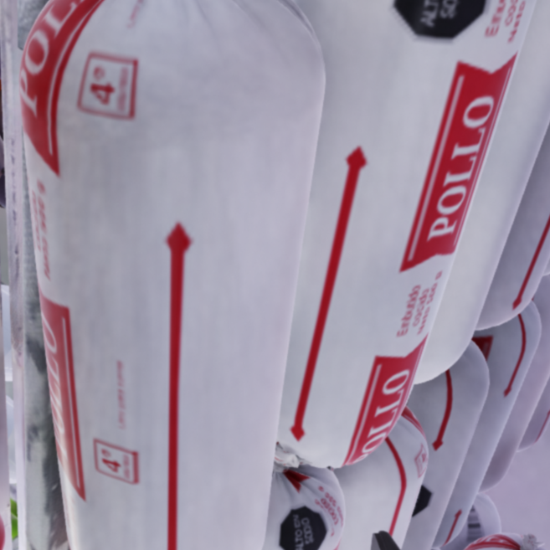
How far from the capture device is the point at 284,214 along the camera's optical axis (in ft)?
0.56

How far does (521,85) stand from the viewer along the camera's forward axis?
0.28 metres

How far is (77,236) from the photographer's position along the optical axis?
0.530 ft

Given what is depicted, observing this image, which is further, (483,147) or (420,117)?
(483,147)

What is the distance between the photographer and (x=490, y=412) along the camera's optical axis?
0.45 metres

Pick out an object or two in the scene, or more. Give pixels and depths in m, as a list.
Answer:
- white sausage (167,523): 0.205 m

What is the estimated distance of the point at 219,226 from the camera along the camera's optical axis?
160 mm

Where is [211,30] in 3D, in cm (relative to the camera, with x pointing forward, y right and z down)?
(15.0, -1.1, -4.3)

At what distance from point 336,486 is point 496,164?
12.6 cm

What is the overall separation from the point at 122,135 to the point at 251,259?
0.04 m

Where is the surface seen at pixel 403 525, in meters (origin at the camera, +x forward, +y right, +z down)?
(0.358, 0.056, 0.108)

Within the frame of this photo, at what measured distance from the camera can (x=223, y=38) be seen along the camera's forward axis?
150 millimetres

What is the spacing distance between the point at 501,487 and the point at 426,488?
1.187 feet

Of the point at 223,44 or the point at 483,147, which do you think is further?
the point at 483,147

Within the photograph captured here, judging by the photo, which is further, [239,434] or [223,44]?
[239,434]

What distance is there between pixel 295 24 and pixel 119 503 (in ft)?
0.39

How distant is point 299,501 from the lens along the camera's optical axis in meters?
0.29

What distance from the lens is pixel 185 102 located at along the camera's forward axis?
146 millimetres
